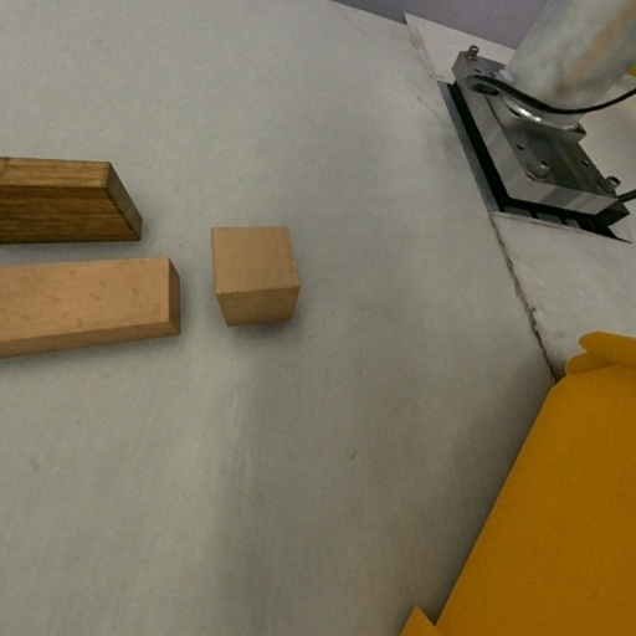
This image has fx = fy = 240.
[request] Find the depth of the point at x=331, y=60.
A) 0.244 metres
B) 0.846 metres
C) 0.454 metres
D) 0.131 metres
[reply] A
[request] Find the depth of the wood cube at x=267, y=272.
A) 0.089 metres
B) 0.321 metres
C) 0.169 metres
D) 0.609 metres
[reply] A
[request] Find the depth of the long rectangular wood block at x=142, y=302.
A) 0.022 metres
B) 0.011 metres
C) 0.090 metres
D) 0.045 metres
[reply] C
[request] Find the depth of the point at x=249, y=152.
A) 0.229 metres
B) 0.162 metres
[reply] B
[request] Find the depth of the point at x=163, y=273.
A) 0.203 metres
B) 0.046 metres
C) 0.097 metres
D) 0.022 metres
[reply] C
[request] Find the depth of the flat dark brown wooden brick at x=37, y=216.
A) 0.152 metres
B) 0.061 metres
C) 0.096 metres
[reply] C
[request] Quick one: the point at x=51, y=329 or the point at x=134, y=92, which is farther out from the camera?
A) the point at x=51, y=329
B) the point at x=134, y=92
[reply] B
